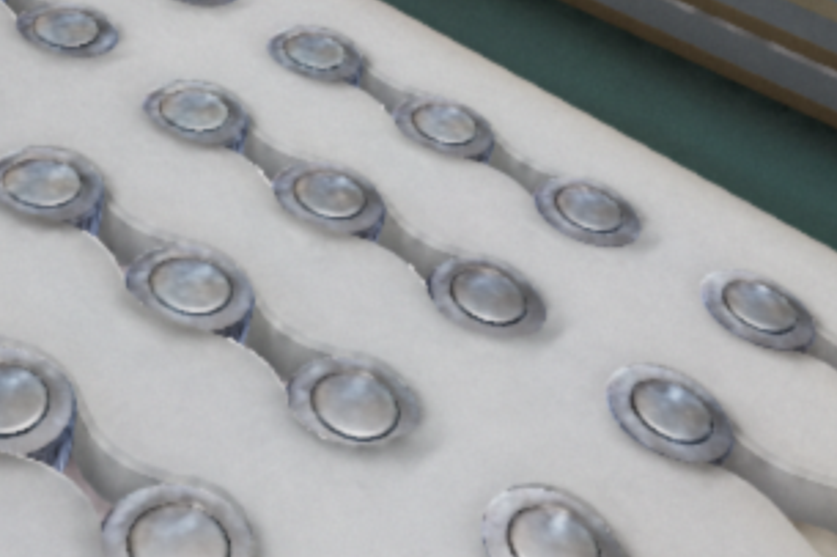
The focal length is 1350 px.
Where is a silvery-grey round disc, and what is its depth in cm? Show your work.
Pixel: (380, 401)
Opposite edges: (288, 400), (416, 400)
Size in the image = 416 - 288 = 128 px
Actual size ≈ 1.2 cm
Distance = focal length · actual size / size in the image = 1350 · 1.2 / 128 = 12.7 cm
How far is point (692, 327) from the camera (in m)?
0.135
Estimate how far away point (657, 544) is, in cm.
11.1
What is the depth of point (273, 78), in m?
0.159
